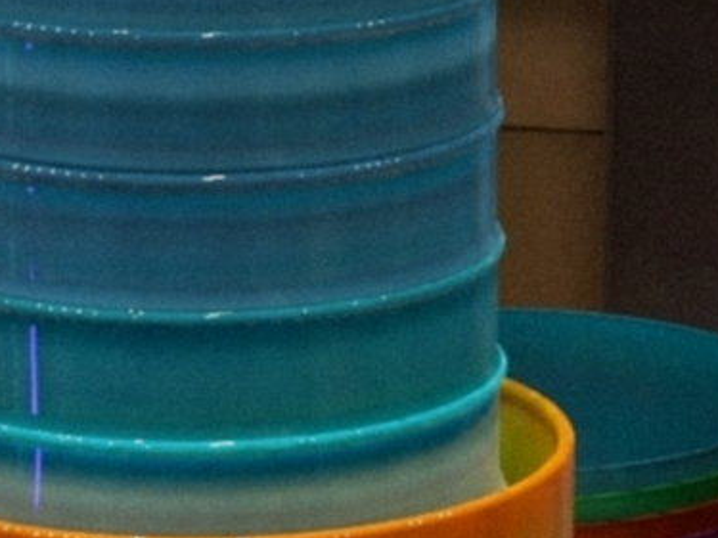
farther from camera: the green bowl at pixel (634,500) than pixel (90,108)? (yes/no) Yes.
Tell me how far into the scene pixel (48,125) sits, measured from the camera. 0.622 meters.
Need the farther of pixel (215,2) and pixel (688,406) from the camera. Pixel (688,406).
